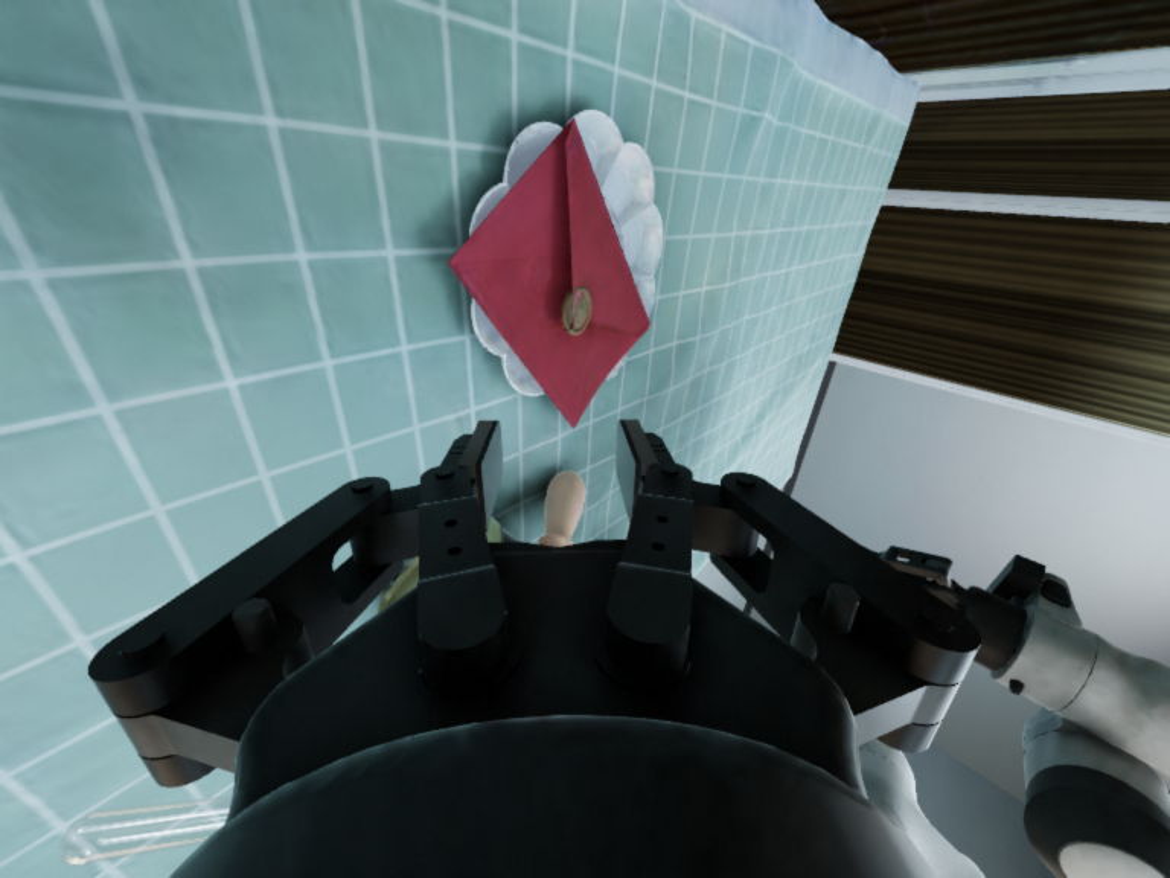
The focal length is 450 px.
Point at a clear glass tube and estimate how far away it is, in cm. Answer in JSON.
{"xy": [186, 820], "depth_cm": 23.6}
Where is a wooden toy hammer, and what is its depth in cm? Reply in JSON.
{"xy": [565, 520], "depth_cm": 34.4}
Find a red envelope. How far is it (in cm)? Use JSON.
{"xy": [540, 241], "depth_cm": 26.1}
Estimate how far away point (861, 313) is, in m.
1.402
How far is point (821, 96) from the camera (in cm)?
47.2
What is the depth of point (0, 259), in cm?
13.7
